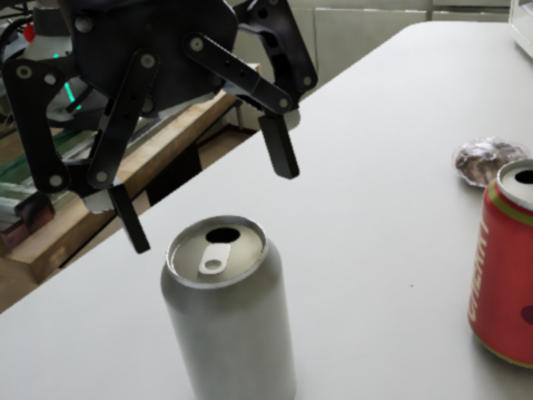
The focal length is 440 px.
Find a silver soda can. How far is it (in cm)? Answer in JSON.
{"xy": [244, 274], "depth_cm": 21.3}
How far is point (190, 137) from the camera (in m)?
0.687
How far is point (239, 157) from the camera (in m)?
0.572
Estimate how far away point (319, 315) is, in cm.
33.6
